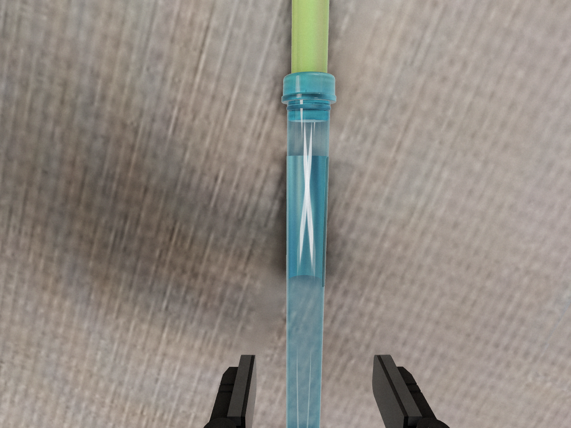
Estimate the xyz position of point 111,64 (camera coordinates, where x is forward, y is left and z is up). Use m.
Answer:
(0.191, 0.105, 0.090)

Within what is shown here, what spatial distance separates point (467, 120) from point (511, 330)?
155 mm

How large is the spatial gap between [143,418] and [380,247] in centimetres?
22.5

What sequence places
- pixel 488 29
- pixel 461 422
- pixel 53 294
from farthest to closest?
pixel 461 422 > pixel 53 294 > pixel 488 29

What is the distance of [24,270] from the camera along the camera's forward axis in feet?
0.72

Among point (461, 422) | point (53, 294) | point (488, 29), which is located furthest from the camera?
point (461, 422)

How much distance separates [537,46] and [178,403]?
343 millimetres

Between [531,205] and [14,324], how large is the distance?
37.0 cm

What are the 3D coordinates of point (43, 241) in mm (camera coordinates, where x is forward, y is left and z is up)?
(215, 165, -19)

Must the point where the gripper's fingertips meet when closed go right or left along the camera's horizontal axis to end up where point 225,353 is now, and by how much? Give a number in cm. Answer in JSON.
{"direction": "left", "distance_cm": 5.9}

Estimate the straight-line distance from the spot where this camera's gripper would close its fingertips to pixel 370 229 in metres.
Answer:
0.10

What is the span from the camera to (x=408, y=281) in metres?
0.22

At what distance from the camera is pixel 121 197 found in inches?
8.19

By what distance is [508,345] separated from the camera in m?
0.23

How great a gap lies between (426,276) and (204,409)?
195mm

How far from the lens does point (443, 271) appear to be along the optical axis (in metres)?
0.22

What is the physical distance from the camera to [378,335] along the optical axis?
0.754 ft

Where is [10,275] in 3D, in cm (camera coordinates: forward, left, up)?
(22.0, 19.3, -4.3)

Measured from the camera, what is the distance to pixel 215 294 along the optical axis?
0.22 meters

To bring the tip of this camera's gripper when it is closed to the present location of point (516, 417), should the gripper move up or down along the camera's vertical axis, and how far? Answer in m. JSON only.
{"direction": "down", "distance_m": 0.082}

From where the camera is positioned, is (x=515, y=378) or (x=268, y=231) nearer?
(x=268, y=231)

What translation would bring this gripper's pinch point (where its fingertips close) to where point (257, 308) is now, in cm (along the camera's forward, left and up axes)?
(7.5, 3.4, 0.9)

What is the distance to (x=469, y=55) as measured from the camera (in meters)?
0.19

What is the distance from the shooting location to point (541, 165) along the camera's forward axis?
0.666ft

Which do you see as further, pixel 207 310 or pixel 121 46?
pixel 207 310

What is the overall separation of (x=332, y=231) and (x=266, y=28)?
13.1cm
